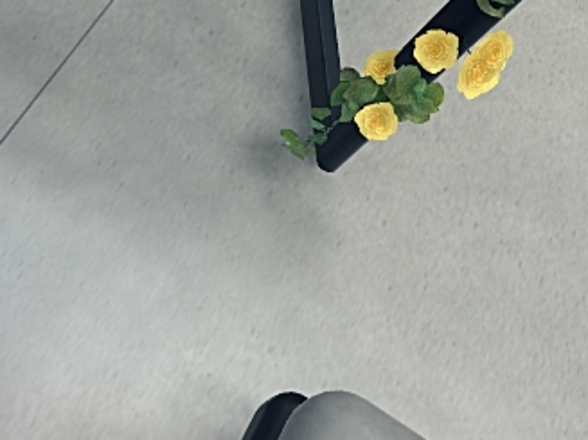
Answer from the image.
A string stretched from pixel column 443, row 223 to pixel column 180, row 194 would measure 30.0cm.
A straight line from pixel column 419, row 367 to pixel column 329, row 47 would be 34.8cm long.
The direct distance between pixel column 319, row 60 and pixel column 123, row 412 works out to 43.5cm.
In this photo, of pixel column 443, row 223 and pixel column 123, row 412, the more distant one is pixel column 443, row 223.
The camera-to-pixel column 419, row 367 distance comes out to 109.9cm.
